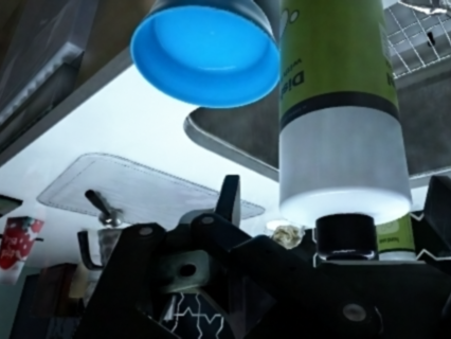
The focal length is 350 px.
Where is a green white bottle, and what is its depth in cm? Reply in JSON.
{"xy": [323, 177], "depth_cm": 14.5}
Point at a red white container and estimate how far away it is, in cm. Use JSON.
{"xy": [18, 228], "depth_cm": 85.5}
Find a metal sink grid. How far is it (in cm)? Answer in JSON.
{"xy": [430, 39], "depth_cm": 60.9}
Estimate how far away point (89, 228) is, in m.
0.970
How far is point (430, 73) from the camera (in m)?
0.672
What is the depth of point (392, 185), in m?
0.144
